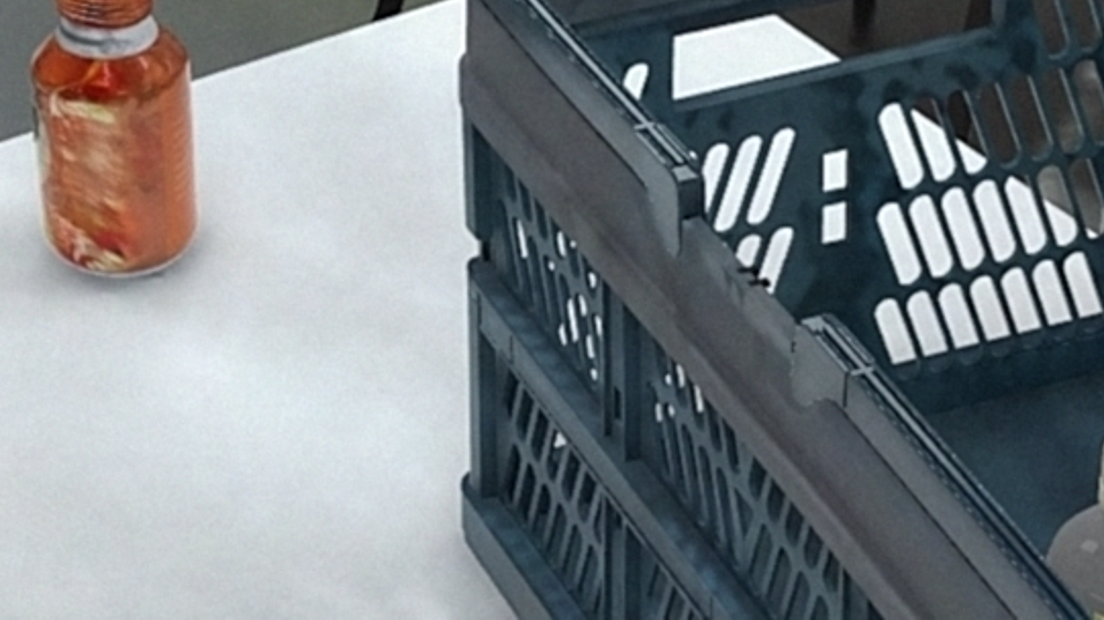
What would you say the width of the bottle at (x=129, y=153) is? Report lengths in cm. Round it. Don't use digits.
Six centimetres.
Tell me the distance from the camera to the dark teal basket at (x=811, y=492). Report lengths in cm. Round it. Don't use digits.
One hundred twenty-five centimetres.
